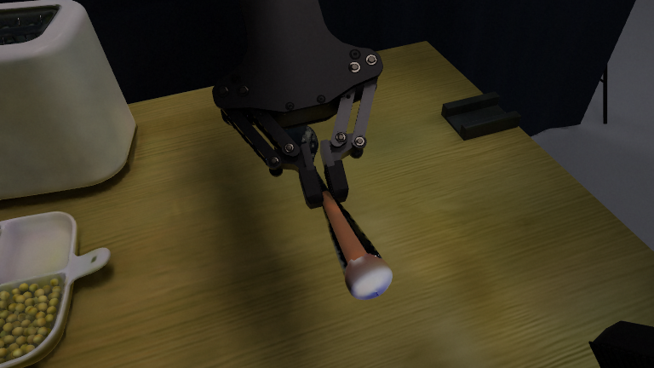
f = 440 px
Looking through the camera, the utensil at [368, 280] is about 0.143 m away.
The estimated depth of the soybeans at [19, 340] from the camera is 0.349 m.
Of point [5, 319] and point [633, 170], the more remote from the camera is point [633, 170].
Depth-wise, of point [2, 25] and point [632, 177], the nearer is point [2, 25].
